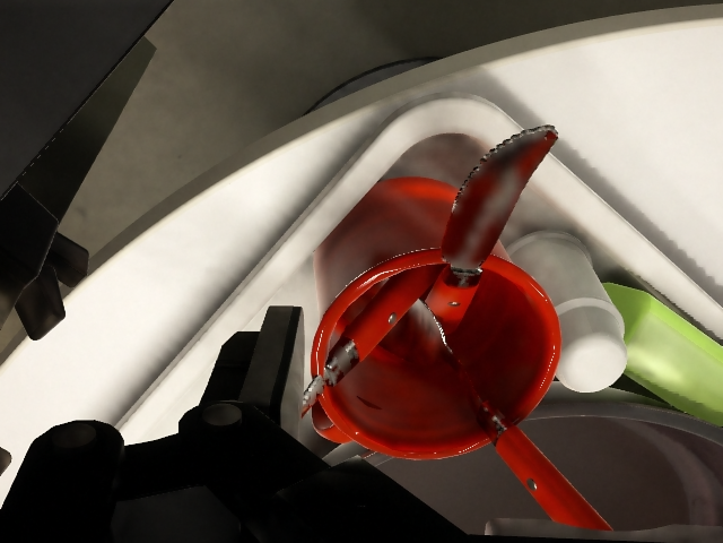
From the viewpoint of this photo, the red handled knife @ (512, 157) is eight inches away.
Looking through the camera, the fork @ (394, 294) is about twelve inches away.
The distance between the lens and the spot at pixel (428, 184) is thirteen inches.
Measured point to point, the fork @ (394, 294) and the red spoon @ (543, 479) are three inches apart.
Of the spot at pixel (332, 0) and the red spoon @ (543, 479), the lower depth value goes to the red spoon @ (543, 479).
